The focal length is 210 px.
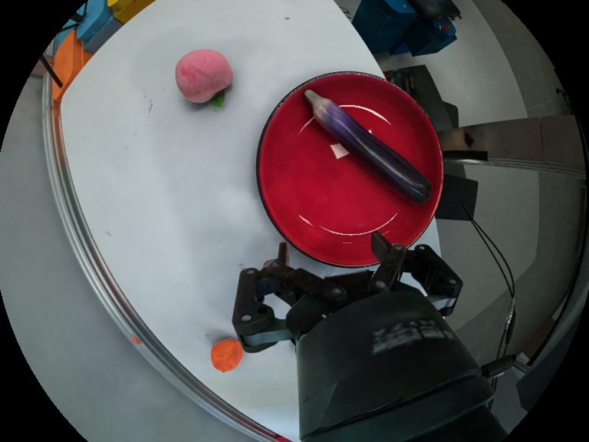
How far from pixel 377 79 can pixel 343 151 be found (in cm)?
10.5

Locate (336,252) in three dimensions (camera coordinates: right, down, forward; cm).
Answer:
(5.4, 4.0, 26.6)

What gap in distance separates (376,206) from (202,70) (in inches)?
10.79

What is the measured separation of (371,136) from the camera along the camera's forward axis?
0.222m

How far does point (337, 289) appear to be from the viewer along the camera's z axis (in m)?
0.108

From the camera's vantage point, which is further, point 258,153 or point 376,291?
point 258,153

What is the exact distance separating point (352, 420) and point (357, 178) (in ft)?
0.833

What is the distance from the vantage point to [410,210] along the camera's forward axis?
0.263 metres

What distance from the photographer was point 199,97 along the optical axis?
0.671 ft

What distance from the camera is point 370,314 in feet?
0.217

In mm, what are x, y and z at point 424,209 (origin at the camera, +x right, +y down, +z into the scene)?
(179, -15, 248)

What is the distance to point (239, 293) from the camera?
12.1cm

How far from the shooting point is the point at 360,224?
0.903 feet

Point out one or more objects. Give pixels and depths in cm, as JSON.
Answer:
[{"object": "pink peach", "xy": [214, 69], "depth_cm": 17.8}, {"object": "purple eggplant", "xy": [347, 126], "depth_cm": 21.0}, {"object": "orange fruit", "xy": [224, 357], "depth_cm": 28.4}]

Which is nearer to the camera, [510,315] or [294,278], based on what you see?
[294,278]

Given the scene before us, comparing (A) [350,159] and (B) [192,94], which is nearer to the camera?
(B) [192,94]

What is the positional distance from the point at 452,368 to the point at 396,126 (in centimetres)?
28.3

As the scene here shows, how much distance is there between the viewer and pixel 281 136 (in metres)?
0.239
